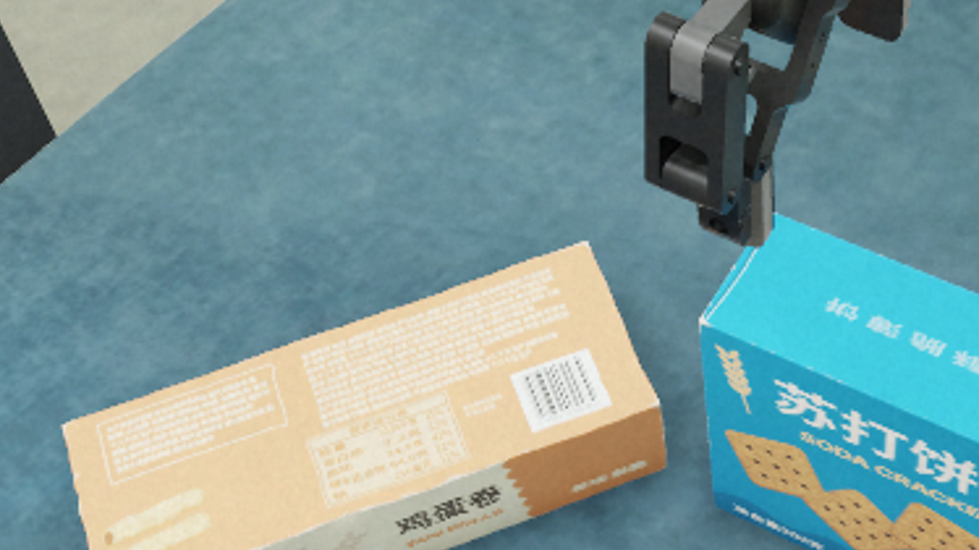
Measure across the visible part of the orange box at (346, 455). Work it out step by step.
True size ≈ 22.5 cm
Edge pixels: (89, 547), (635, 353)
Size in pixels = sqrt((635 - 89)^2 + (547 - 353)^2) = 579 px
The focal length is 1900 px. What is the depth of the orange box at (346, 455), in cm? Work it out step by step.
Depth = focal length * true size / size in pixels = 1900 * 22.5 / 579 = 73.8 cm
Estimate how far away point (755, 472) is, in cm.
73.3
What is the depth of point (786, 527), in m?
0.76
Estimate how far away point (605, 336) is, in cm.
76.9
